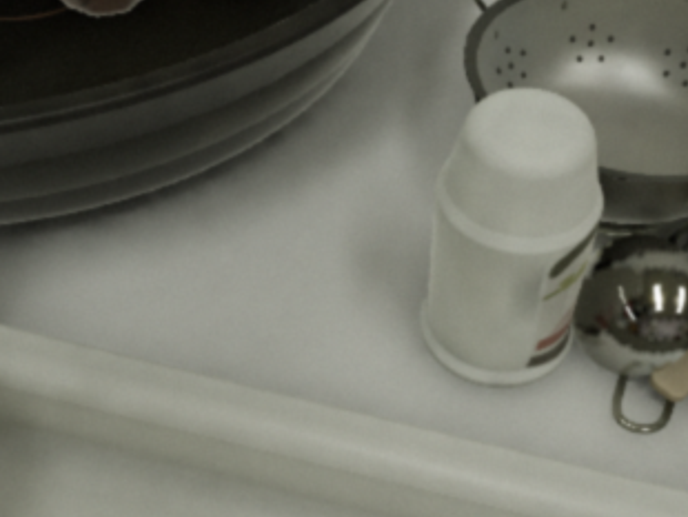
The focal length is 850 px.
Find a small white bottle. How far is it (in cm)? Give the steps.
Location: (496, 256)
Edge pixels: (430, 264), (579, 288)
Apparent size = sqrt((579 - 430)**2 + (288 - 264)**2) = 151 px
Physical size ~ 3.6 cm
Distance from the camera = focal length * physical size / apparent size = 850 * 3.6 / 151 = 20.3 cm
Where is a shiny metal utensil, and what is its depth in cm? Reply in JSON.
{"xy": [655, 298], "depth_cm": 21.4}
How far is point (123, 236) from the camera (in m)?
0.24
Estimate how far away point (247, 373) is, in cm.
22.1
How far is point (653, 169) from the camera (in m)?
0.27
